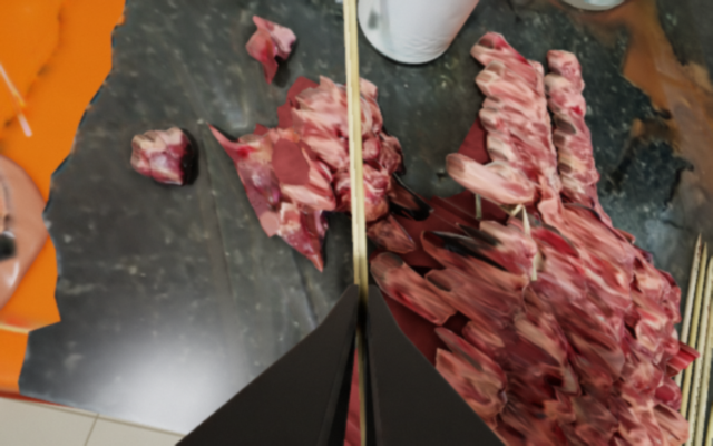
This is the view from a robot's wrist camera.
depth of the bamboo skewer seen at (706, 304): 30.7cm
the bamboo skewer seen at (706, 304) lateral side relative to the gripper: right
